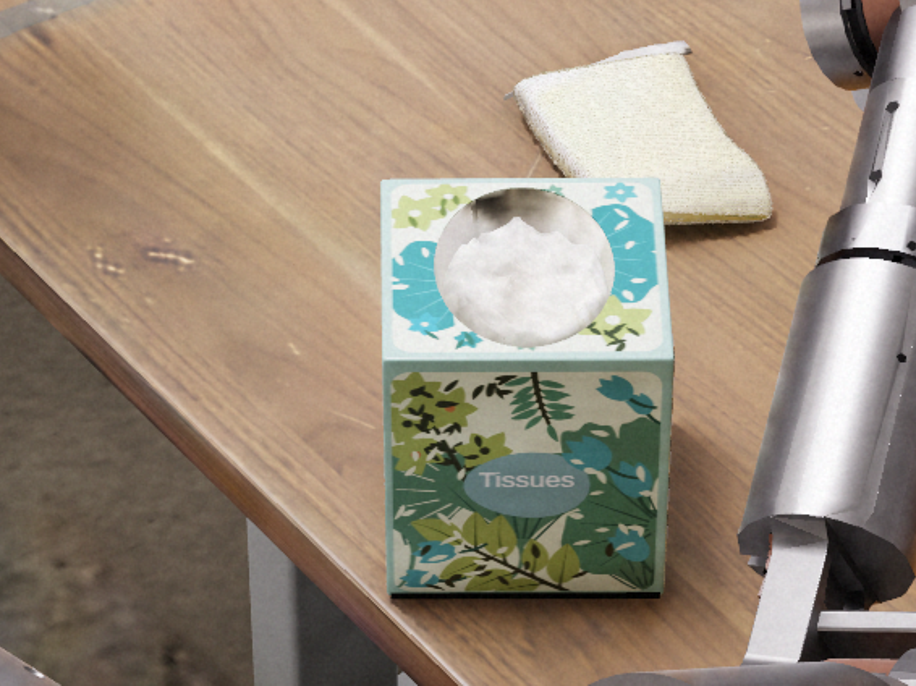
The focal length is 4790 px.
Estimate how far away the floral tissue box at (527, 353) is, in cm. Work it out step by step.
Physical size ~ 16.9 cm
Edges: (527, 178), (527, 598)
Size in pixels = 598 - 178 = 420 px
Depth = focal length * physical size / size in pixels = 4790 * 16.9 / 420 = 192.7 cm
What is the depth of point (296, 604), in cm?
289.0
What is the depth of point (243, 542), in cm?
323.8
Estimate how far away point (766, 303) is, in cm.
207.0
